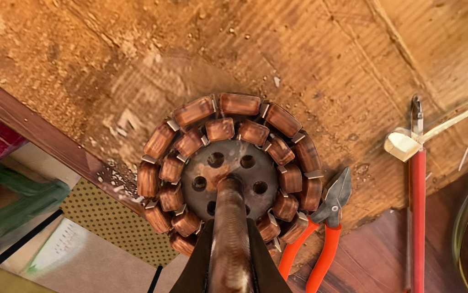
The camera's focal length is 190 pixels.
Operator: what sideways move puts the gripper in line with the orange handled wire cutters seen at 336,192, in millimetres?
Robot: 102 mm right
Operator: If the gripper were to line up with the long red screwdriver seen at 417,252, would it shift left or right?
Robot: right
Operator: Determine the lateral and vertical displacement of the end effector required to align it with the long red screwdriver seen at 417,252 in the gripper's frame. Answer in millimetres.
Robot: 206 mm right, 123 mm down
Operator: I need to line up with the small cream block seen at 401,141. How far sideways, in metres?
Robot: 0.149 m right
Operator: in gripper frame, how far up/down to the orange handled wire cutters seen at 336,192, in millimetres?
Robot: 45 mm down
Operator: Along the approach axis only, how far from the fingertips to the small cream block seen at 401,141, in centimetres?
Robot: ~7.6 cm
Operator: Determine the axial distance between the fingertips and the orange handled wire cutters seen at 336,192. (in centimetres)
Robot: ~6.7 cm
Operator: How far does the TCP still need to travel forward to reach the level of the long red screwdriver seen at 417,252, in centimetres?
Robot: ~5.0 cm
